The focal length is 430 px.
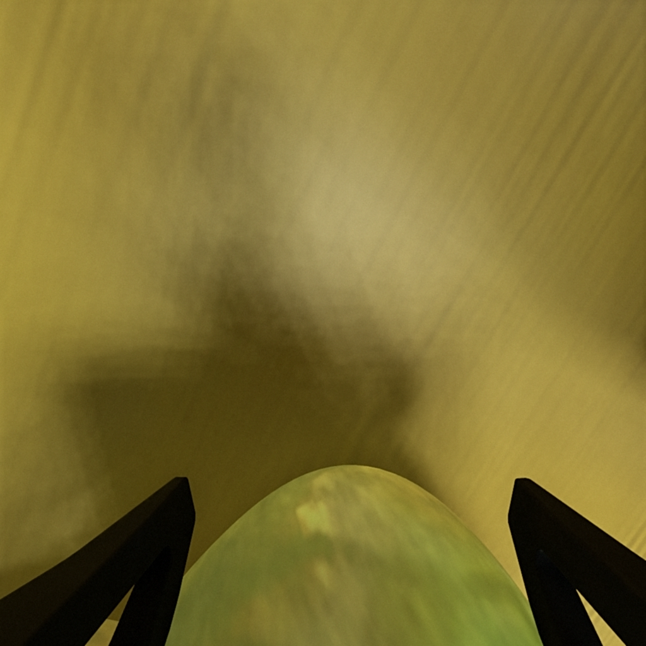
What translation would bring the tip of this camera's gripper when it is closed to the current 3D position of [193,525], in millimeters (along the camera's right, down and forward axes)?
(-38, 8, 2)

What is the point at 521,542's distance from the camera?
0.097m

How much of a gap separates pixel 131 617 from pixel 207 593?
1.5 cm

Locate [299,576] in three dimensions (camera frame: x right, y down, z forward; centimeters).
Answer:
(-0.4, 4.8, 8.2)

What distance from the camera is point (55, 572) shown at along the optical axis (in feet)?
0.220

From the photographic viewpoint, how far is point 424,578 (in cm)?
8.1

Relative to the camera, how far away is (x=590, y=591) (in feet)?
0.233

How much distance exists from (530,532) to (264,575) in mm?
56

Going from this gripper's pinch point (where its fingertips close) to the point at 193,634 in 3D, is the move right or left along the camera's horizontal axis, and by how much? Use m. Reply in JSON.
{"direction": "left", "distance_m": 0.032}

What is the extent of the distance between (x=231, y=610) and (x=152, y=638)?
0.017 meters

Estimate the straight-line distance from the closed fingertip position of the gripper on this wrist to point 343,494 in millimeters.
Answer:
10

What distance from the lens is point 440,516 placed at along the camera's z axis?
9.8 cm

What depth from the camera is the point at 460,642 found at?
7.6 centimetres

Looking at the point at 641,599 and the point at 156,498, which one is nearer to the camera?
the point at 641,599

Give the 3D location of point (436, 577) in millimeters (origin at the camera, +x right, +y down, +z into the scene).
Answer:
(22, 49, 82)

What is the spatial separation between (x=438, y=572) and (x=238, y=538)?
0.148ft

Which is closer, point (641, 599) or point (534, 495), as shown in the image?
point (641, 599)

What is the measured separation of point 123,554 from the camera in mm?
75

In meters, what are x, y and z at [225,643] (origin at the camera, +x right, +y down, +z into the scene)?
(-0.018, 0.060, 0.080)

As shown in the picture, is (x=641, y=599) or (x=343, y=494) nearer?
(x=641, y=599)

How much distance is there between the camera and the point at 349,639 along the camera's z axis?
0.074m

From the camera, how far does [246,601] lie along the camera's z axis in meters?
0.083

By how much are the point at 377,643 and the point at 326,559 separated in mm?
16

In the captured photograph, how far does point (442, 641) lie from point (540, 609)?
2.7cm
